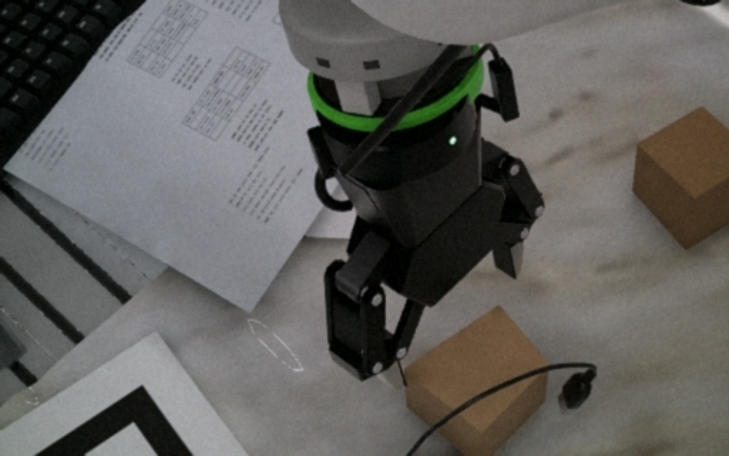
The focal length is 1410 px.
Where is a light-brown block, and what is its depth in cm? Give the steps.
Pixel: (695, 161)
Edge pixels: (661, 129), (721, 228)
Apparent size = √((721 − 661)² + (228 − 129)²) = 116 px
Real size ≈ 7.6 cm
Depth = focal length × real size ÷ apparent size = 1410 × 7.6 ÷ 116 = 92.4 cm
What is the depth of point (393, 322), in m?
0.896
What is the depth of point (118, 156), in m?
0.958
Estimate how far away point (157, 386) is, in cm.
87.7
